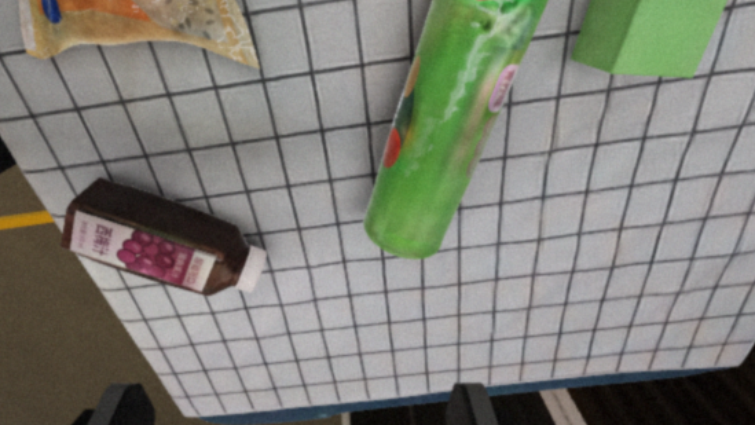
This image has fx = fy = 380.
the green cube located at (633, 43) distance along gripper axis ... 0.179 m
distance, fingertips to the green cylindrical snack can located at (451, 69) ... 0.187 m
the green cube located at (633, 43) lateral displacement relative to the gripper ... right 0.194 m
claw tip to the dark purple juice bottle located at (201, 242) distance ... 0.220 m
sideways offset of pixel (702, 41) from fingertips ... right 0.236 m
pixel (572, 123) left or right of hand ... right
